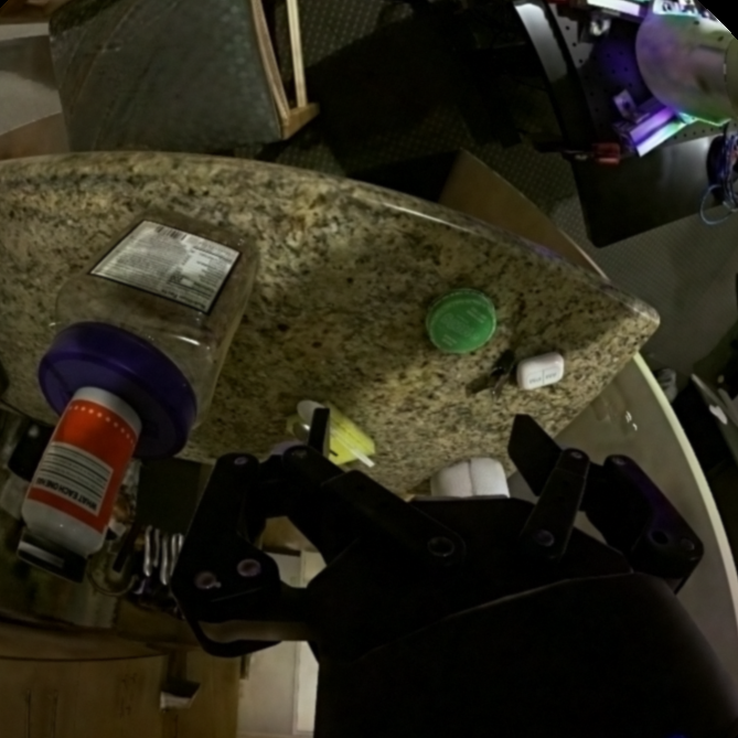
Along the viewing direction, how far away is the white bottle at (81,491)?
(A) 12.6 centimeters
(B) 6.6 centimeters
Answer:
A
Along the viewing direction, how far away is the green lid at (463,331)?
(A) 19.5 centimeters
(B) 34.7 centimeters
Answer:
B
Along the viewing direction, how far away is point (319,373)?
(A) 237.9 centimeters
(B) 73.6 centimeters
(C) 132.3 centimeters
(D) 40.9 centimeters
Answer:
D
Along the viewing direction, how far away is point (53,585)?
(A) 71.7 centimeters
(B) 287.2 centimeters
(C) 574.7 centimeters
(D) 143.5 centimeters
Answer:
A
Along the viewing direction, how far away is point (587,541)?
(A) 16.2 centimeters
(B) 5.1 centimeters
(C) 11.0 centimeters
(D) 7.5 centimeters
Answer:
D
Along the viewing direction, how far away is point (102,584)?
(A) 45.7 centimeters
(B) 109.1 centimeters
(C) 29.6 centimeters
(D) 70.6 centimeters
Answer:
B
